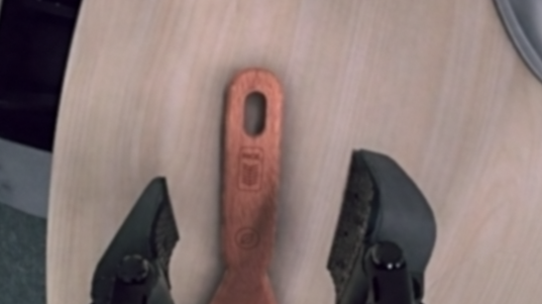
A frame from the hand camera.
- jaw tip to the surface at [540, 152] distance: 7.1 inches
